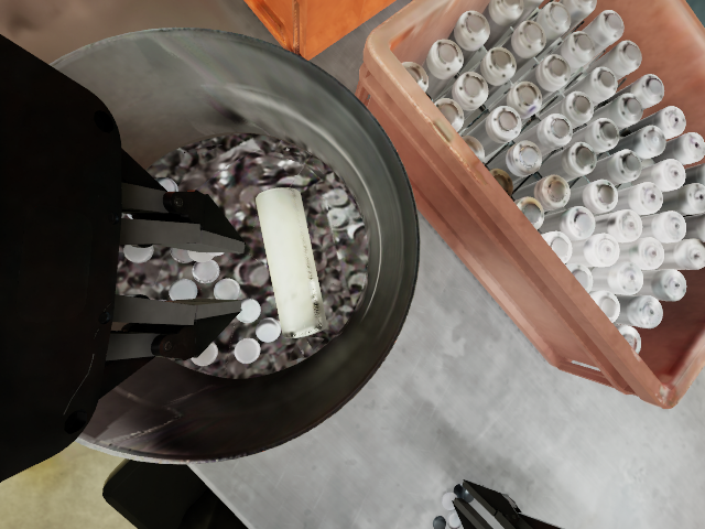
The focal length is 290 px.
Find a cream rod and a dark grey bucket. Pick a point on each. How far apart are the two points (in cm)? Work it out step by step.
Cream rod: at (296, 283), depth ~ 20.1 cm
Dark grey bucket: at (294, 95), depth ~ 18.2 cm
Offset in the image plane ~ 12.2 cm
Depth offset = 20.1 - 18.2 = 1.9 cm
Distance = sqrt(offset in the image plane**2 + depth offset**2) = sqrt(12.2**2 + 1.9**2) = 12.3 cm
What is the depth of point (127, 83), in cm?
15.8
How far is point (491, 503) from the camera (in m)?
0.298
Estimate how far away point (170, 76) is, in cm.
16.6
